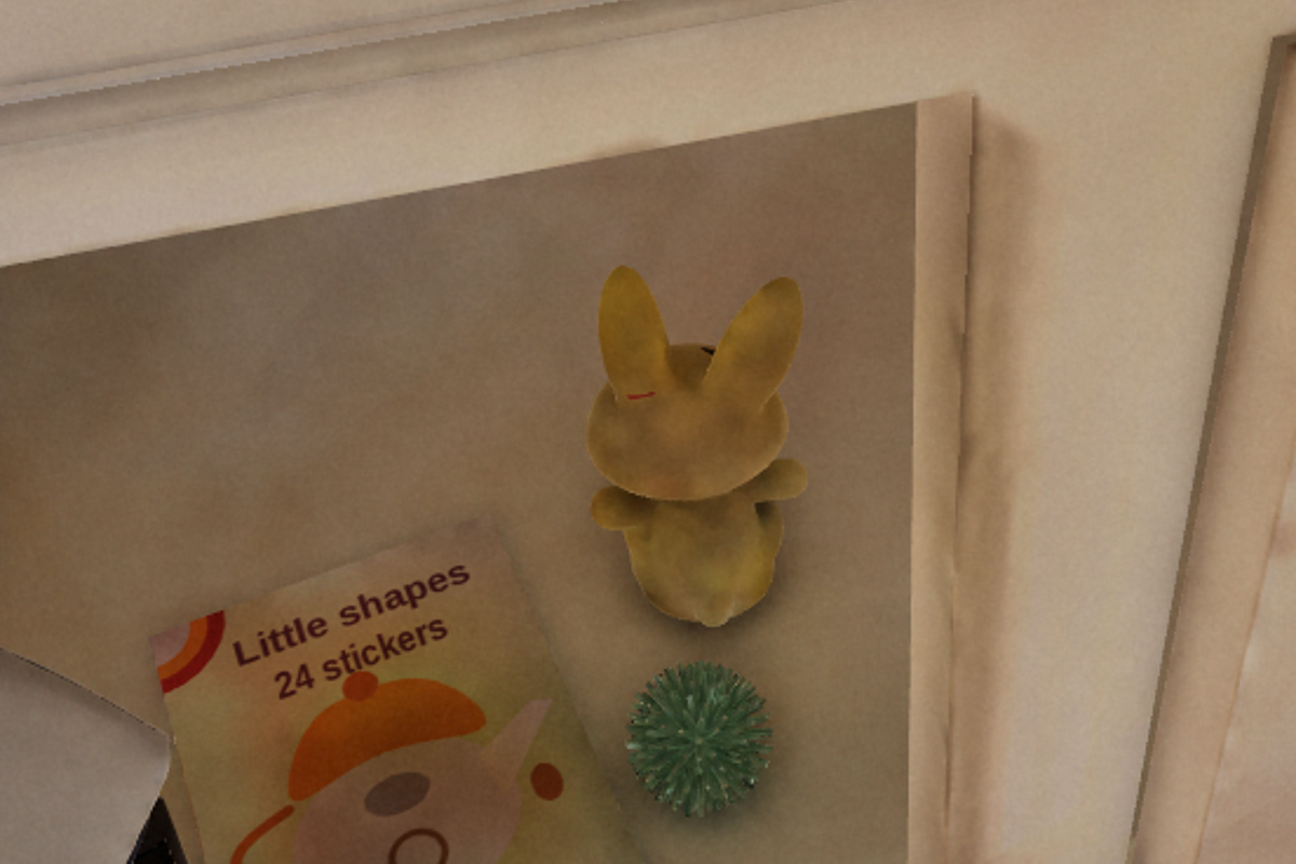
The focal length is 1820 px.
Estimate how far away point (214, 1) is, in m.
0.186
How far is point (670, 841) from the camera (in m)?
0.481
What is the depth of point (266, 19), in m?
0.189
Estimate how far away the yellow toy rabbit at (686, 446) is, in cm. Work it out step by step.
Real size ≈ 5.2 cm
Edge pixels: (584, 440), (776, 453)
Size in pixels = √((776 - 584)² + (453 - 440)²) = 192 px
Depth = focal length · real size / size in pixels = 1820 · 5.2 / 192 = 49.3 cm
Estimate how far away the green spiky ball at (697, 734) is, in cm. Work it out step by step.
Real size ≈ 3.9 cm
Edge pixels: (645, 683), (751, 788)
Size in pixels = √((751 - 645)² + (788 - 683)²) = 149 px
Depth = focal length · real size / size in pixels = 1820 · 3.9 / 149 = 47.6 cm
